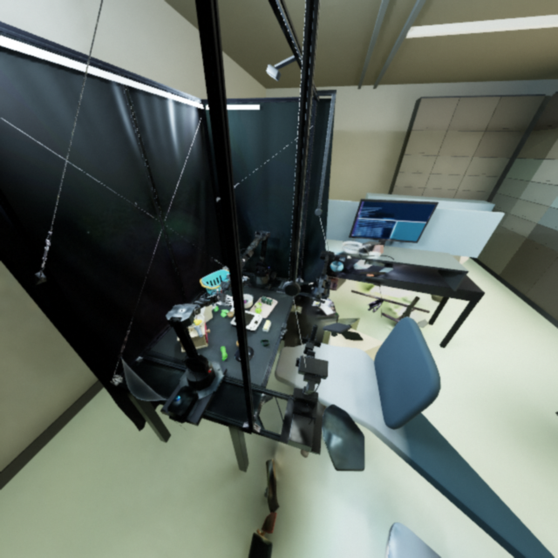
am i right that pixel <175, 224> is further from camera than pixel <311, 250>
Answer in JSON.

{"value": false}

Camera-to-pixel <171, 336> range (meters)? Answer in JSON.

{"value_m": 1.28}

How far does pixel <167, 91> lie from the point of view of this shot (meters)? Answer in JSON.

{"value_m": 1.05}

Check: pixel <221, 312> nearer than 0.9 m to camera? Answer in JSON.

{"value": false}

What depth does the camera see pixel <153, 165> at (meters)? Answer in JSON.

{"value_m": 1.05}

